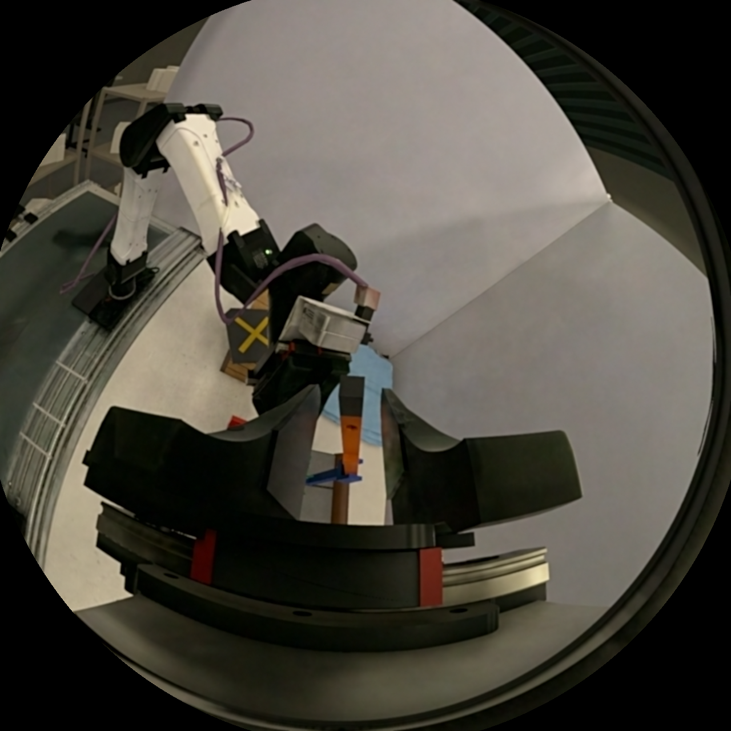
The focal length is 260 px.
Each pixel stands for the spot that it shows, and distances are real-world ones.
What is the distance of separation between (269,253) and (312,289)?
86mm

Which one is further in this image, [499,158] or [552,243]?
[552,243]

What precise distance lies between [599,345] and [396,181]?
22.77 inches

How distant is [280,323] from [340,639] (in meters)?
0.271

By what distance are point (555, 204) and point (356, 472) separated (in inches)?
30.84

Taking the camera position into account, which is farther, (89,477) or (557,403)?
(557,403)

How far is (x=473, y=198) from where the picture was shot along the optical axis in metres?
0.528

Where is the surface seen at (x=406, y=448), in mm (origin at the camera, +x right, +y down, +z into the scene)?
(13, 26, 80)

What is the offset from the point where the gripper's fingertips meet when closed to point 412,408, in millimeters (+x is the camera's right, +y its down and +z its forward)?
(153, 122, 649)

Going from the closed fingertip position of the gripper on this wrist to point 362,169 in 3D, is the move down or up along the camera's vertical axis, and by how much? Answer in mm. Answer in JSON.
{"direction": "up", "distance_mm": 471}

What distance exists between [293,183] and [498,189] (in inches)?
20.16

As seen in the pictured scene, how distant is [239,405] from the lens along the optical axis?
516 millimetres

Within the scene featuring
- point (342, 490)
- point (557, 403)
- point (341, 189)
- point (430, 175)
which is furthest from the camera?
point (341, 189)

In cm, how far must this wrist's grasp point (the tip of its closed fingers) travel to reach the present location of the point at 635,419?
49.1

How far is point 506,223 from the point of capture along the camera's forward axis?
1.843 ft

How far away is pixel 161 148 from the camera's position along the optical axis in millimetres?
164

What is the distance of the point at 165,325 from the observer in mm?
470

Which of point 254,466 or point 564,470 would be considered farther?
point 254,466

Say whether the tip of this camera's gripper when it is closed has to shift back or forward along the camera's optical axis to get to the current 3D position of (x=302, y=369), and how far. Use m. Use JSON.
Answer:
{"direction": "forward", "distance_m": 0.077}

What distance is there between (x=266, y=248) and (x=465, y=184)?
1.698 ft

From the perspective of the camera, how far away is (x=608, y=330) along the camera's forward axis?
1.220 feet

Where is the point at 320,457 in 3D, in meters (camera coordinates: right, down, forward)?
(-0.076, 0.154, 0.422)

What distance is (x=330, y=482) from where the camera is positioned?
0.405m

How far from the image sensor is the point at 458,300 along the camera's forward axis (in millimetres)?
786

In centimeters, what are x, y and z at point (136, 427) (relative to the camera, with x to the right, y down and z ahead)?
(-3.8, 1.0, 3.1)

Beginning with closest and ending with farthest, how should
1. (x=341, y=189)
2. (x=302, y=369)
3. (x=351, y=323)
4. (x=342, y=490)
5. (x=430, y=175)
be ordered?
1. (x=351, y=323)
2. (x=302, y=369)
3. (x=342, y=490)
4. (x=430, y=175)
5. (x=341, y=189)

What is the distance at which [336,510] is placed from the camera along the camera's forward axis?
374 millimetres
